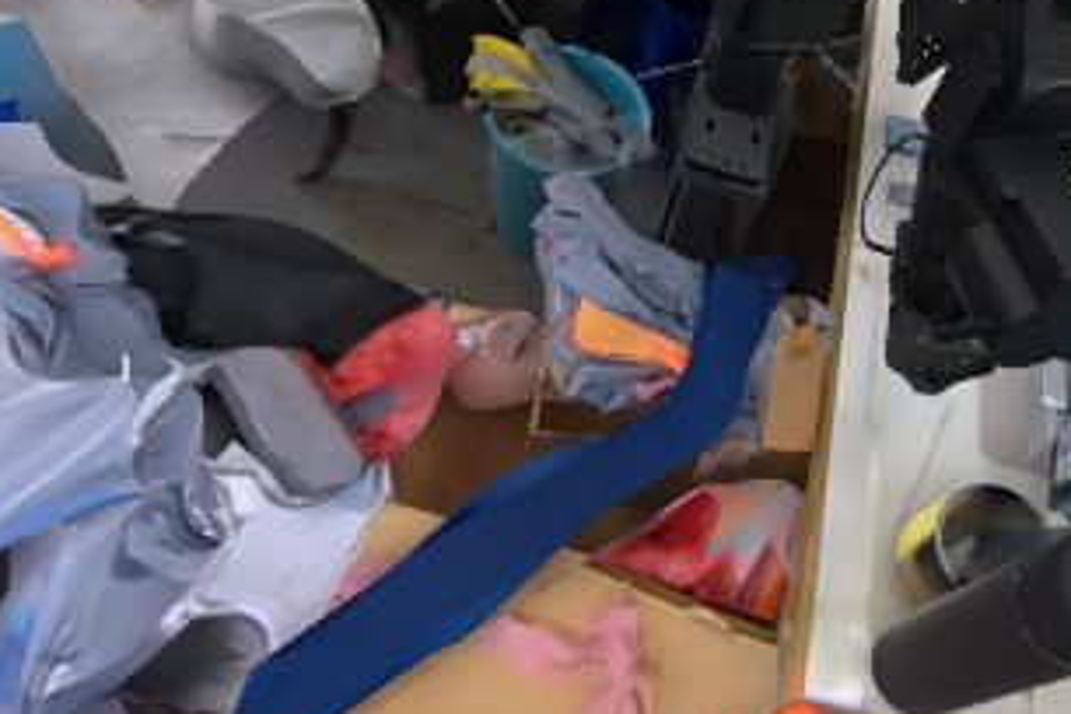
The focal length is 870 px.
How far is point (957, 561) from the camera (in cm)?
58.4
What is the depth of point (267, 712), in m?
0.499
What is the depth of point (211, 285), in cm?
73.6
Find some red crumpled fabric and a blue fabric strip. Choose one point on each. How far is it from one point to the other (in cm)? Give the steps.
Red crumpled fabric: at (715, 551), depth: about 64.5 cm
Blue fabric strip: at (596, 488), depth: about 60.3 cm
Difference in the image plane: about 10.0 cm
Depth difference = 64.5 - 60.3 = 4.2 cm
Distance = sqrt(difference in the image plane^2 + depth difference^2) = sqrt(10.0^2 + 4.2^2) = 10.8 cm
